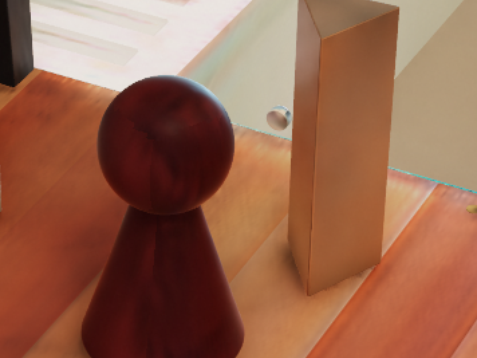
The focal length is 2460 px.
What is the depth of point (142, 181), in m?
0.548
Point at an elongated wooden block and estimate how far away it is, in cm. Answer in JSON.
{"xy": [335, 196], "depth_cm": 59.0}
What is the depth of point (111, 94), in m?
0.681
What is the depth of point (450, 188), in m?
0.641
